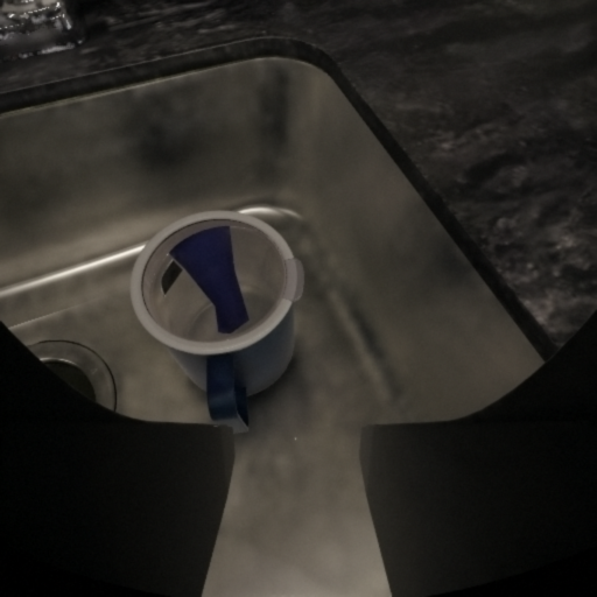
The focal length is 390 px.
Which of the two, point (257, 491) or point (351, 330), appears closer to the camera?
point (257, 491)

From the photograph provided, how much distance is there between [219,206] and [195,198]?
0.025 metres

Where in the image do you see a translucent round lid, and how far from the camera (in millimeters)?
(210, 271), 224 millimeters

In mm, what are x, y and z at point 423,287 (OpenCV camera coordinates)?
(73, -6, 227)

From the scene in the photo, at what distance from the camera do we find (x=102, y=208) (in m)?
0.299

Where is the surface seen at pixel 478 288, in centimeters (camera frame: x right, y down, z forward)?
(8.5, -0.5, 18.4)

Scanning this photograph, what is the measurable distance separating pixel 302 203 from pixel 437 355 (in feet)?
0.595

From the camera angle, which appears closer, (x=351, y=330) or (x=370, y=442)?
(x=370, y=442)

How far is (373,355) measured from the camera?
0.991ft

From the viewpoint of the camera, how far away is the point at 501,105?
0.222 metres

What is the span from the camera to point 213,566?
0.240m

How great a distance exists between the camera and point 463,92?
22.7cm

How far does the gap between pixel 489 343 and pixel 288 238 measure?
0.685 ft

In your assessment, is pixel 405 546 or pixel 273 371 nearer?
pixel 405 546

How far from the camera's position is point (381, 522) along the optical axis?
0.290 ft

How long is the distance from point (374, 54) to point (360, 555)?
1.025 feet

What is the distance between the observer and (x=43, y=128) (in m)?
0.243

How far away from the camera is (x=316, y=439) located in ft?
0.907
